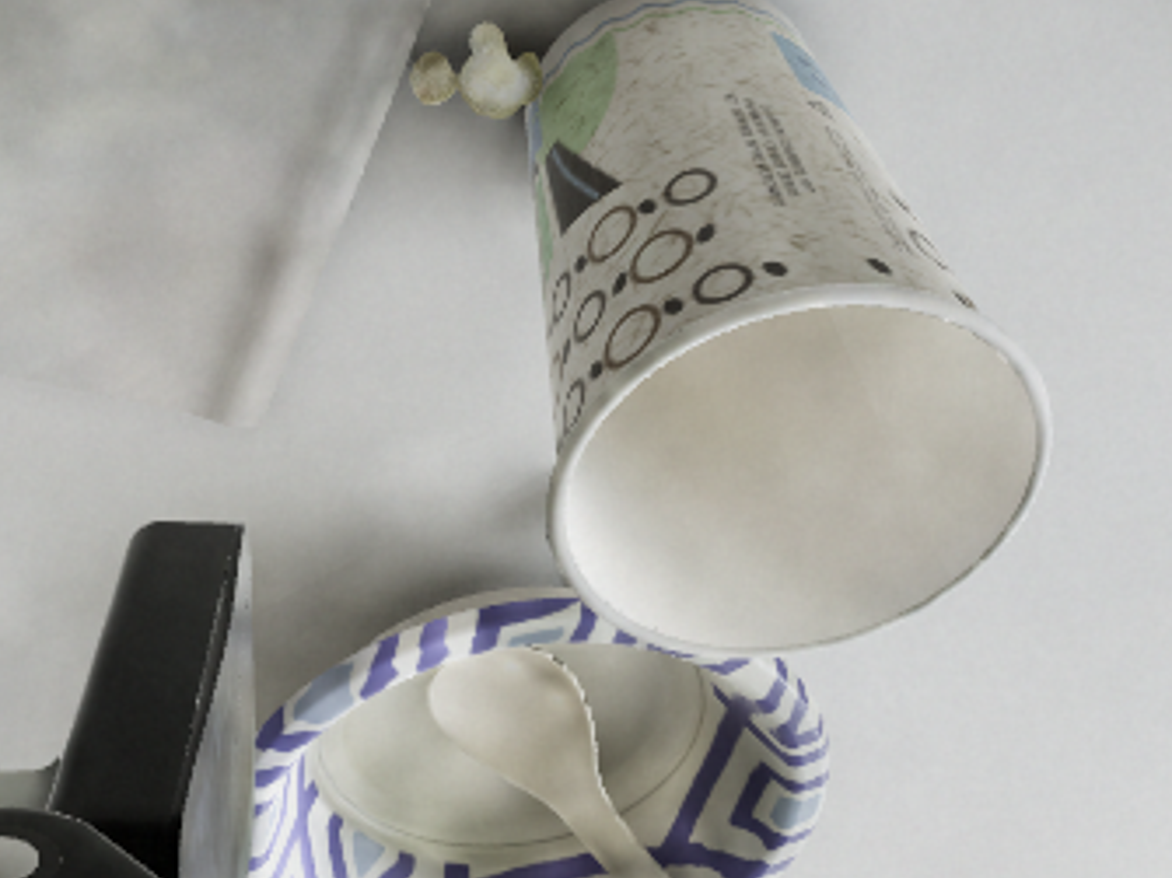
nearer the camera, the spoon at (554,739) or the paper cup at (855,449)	The paper cup
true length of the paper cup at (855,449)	13 cm
